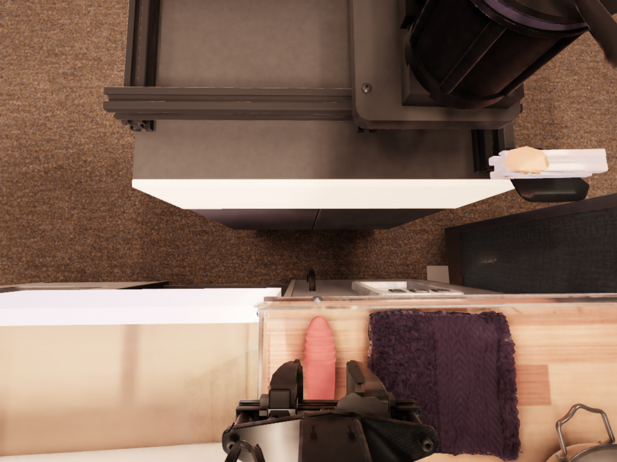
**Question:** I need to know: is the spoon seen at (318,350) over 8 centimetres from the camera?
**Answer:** yes

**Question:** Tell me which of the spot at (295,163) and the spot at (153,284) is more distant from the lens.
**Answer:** spot at (153,284)

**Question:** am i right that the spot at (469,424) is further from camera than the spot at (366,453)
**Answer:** yes

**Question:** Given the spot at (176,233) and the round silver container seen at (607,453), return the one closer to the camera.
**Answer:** round silver container seen at (607,453)

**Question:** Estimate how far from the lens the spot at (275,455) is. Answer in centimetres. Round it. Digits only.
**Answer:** 13

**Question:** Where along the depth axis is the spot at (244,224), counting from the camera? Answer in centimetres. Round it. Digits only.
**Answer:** 56

